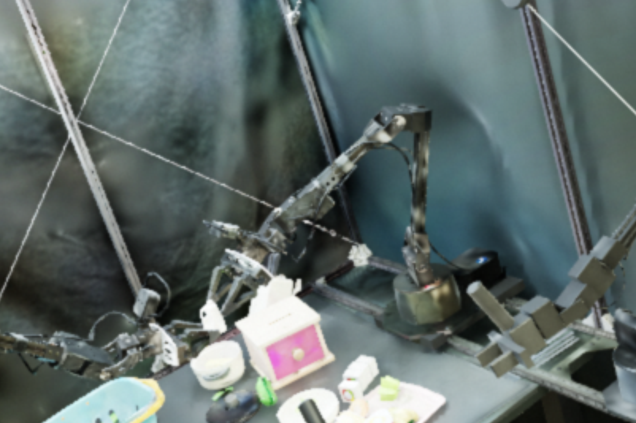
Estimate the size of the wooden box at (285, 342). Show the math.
Real span: about 17.4 cm
Edges: (268, 307), (302, 375)
Span in the image = sqrt((302 - 268)^2 + (375 - 307)^2) = 76 px
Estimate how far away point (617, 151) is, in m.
1.315
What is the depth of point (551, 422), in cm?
158.1
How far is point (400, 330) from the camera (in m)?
1.610
